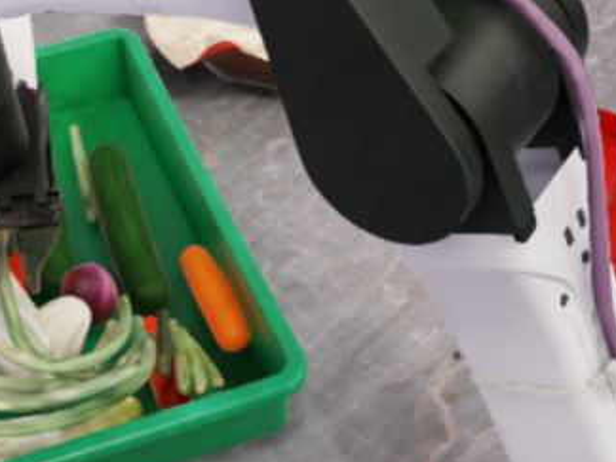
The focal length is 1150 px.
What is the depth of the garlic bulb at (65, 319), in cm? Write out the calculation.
True size ≈ 3.4 cm
Endpoints: (54, 300), (81, 347)
Apparent size = √((81 - 54)² + (347 - 300)²) = 54 px
Depth = focal length · true size / apparent size = 1150 · 3.4 / 54 = 72.4 cm
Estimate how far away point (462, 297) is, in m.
0.416
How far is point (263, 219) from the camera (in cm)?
84.3
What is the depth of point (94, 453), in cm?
64.6
